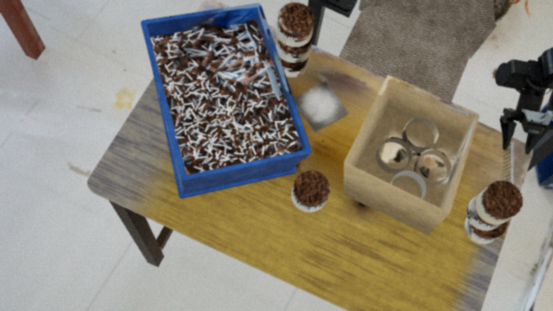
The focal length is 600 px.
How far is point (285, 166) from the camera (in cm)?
142.1
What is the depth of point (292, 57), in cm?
147.5
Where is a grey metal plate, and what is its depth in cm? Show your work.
Location: (323, 100)
Endpoints: (310, 88), (330, 124)
Apparent size = sqrt((330 - 310)**2 + (124 - 88)**2) = 41 px
Real size ~ 10.8 cm
Distance from the camera = focal length * real size / apparent size = 600 * 10.8 / 41 = 158.0 cm
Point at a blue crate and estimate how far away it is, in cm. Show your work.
Location: (210, 177)
Endpoints: (209, 10), (247, 184)
Apparent size = sqrt((247 - 209)**2 + (184 - 10)**2) = 178 px
Real size ~ 42.8 cm
Distance from the camera = focal length * real size / apparent size = 600 * 42.8 / 178 = 144.3 cm
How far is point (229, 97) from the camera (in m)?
1.404
